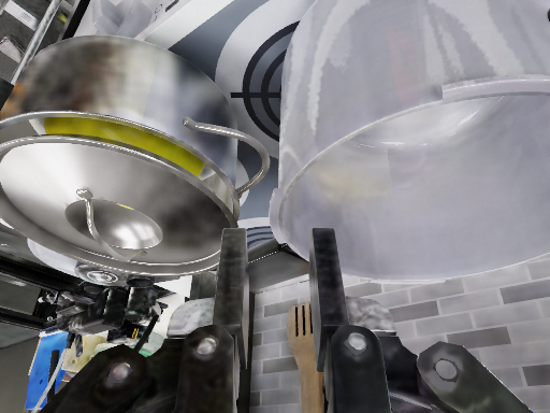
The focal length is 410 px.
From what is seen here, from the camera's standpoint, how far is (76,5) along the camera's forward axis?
0.376m

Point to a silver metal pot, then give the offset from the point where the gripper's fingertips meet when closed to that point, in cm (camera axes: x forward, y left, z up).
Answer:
[129,67], offset (3.4, 6.2, 7.2)

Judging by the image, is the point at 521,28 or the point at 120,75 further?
the point at 120,75

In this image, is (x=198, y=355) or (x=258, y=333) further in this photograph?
(x=258, y=333)

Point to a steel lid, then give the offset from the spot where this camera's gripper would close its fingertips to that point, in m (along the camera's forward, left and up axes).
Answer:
(38,184), offset (0.044, 0.105, 0.024)

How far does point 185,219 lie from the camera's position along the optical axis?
0.192m

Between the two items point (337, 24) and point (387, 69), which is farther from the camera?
point (337, 24)

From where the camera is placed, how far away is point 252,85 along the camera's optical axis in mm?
207

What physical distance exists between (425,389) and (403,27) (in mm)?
96

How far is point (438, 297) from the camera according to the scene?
0.336 meters

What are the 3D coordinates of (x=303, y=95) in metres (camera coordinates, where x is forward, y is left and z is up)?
(0.139, -0.010, 0.038)

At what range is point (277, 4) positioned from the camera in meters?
0.170

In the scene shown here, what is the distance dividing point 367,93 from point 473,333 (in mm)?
265

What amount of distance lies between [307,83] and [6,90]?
0.432 m

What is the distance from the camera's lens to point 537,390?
0.271 m

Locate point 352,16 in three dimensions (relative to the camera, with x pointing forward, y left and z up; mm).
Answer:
(133, -25, 62)

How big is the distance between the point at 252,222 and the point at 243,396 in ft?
0.609

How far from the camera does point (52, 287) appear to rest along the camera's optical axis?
0.489m

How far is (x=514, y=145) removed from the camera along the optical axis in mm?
195
